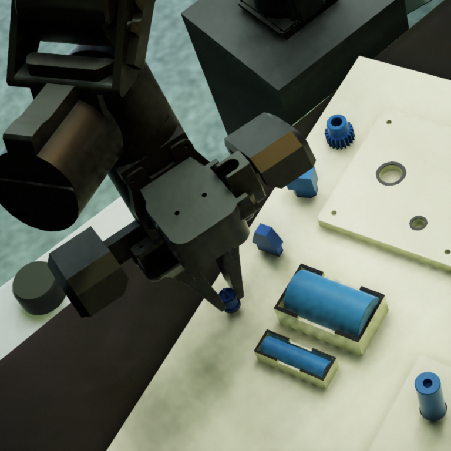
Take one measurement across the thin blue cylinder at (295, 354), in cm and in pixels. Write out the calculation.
Physical size ≈ 1.3 cm
Edge pixels: (291, 365), (298, 348)
Size in the image = √((298 − 291)² + (365 − 348)²) = 18 px
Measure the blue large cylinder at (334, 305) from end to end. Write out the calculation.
Physical size ≈ 5.9 cm
Edge pixels: (287, 288), (368, 318)
Size in the image = √((368 − 287)² + (318 − 288)²) = 86 px
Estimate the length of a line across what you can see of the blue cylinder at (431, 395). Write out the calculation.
Physical size ≈ 1.6 cm
Edge pixels: (418, 399), (442, 393)
Size in the image = √((442 − 418)² + (399 − 393)²) = 25 px
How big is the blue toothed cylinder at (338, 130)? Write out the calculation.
Physical size ≈ 2.6 cm
Edge pixels: (334, 115), (343, 146)
Size in the image = √((343 − 334)² + (146 − 115)²) = 32 px
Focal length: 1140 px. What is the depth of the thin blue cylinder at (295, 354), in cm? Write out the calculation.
Distance from the camera = focal length × physical size / size in the image = 1140 × 1.3 / 18 = 82.3 cm
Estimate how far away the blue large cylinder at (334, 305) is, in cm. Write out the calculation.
Distance from the camera = focal length × physical size / size in the image = 1140 × 5.9 / 86 = 78.2 cm
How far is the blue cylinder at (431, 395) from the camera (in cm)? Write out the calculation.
Distance from the camera = focal length × physical size / size in the image = 1140 × 1.6 / 25 = 73.0 cm
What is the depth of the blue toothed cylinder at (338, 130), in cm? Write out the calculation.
Distance from the camera = focal length × physical size / size in the image = 1140 × 2.6 / 32 = 92.6 cm
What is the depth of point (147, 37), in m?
0.66
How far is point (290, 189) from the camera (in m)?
0.85
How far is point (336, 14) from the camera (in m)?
0.97
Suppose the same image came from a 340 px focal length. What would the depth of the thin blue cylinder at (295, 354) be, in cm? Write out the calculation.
Distance from the camera = focal length × physical size / size in the image = 340 × 1.3 / 18 = 24.6 cm
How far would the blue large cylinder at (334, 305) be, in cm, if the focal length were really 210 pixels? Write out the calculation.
Distance from the camera = focal length × physical size / size in the image = 210 × 5.9 / 86 = 14.4 cm
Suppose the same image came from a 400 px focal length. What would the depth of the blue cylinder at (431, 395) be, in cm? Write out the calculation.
Distance from the camera = focal length × physical size / size in the image = 400 × 1.6 / 25 = 25.6 cm
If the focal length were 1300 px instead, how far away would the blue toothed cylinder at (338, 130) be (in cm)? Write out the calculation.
Distance from the camera = focal length × physical size / size in the image = 1300 × 2.6 / 32 = 105.6 cm
